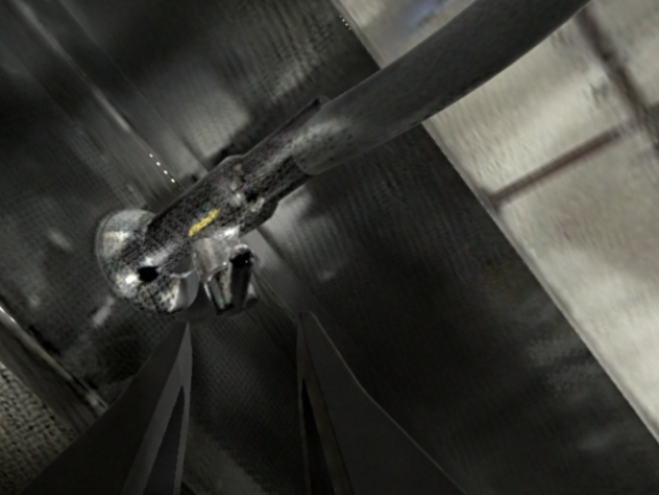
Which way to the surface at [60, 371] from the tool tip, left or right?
left
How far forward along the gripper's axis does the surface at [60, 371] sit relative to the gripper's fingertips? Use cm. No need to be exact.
2
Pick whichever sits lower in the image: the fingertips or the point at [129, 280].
the fingertips
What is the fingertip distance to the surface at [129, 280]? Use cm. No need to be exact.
9
